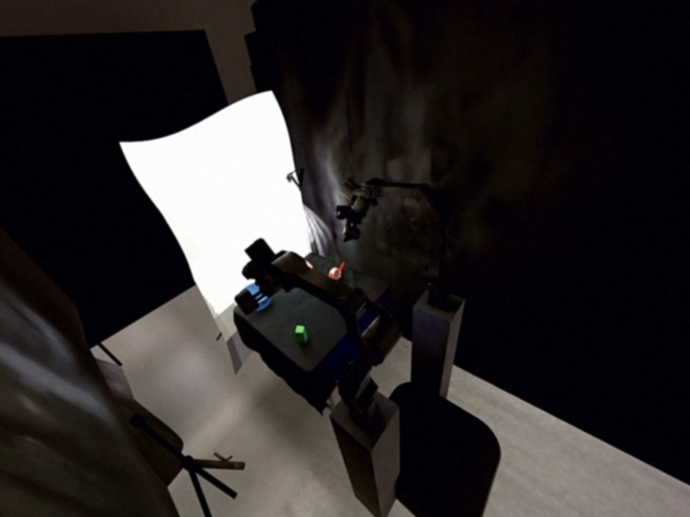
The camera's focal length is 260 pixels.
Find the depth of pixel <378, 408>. 73.8 cm
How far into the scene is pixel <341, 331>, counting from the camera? 96.9 cm
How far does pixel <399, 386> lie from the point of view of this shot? 131.5 cm
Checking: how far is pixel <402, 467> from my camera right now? 104.5 cm
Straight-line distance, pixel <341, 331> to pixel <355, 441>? 35.1 cm
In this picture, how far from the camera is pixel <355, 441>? 69.6 cm
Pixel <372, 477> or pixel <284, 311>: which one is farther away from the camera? pixel <284, 311>
